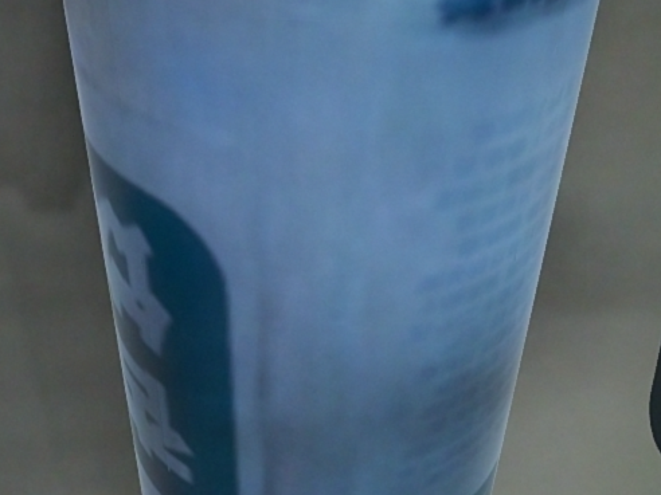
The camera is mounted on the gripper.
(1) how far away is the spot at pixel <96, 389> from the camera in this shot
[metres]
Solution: Approximately 0.160 metres.
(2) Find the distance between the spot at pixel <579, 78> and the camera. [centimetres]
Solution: Approximately 8.4 centimetres.
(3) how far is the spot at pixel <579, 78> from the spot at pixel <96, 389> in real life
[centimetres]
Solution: Approximately 10.9 centimetres.
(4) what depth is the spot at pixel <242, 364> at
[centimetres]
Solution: Approximately 8.7 centimetres.
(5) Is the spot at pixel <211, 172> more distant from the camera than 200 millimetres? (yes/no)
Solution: No.
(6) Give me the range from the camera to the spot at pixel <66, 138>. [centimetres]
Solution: Approximately 12.9 centimetres.
